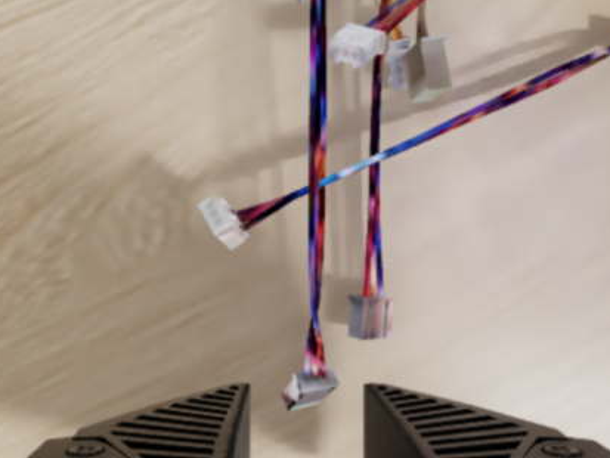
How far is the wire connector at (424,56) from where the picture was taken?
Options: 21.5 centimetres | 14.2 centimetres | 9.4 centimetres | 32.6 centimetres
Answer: 14.2 centimetres
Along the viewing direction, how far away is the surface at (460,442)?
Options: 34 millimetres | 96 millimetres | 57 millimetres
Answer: 96 millimetres
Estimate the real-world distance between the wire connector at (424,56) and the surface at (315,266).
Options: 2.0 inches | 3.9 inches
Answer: 2.0 inches
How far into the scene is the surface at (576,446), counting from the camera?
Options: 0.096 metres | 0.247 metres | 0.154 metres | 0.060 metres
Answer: 0.096 metres
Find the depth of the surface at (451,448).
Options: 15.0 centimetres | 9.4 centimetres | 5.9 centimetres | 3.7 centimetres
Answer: 9.4 centimetres
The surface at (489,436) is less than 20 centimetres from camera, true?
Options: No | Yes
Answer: Yes
